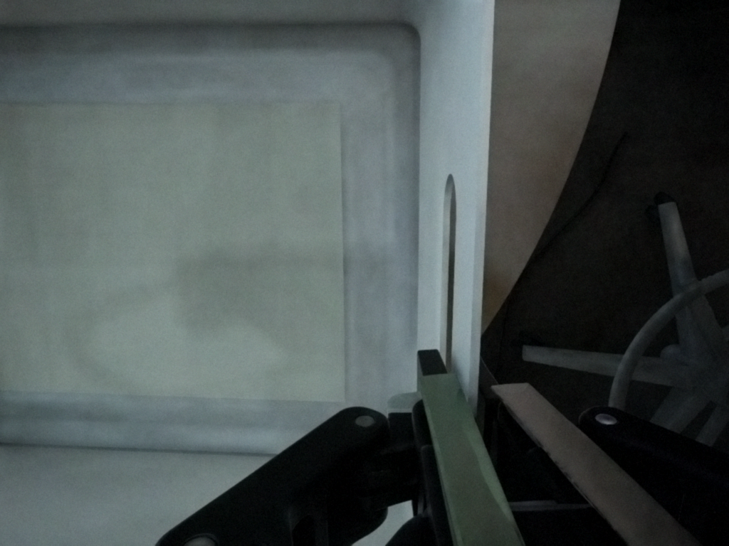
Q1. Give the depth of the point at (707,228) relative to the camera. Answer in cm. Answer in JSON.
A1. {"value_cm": 107.8}

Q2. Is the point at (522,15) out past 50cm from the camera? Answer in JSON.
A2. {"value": false}

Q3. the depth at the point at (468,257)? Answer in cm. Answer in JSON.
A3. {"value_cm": 13.4}

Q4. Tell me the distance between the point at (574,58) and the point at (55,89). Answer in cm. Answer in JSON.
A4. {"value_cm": 30.7}

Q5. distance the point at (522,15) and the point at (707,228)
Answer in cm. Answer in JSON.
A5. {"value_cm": 102.8}

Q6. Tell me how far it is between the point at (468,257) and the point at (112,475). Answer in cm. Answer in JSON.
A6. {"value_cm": 27.4}

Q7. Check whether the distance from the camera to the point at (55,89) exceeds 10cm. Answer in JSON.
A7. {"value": true}

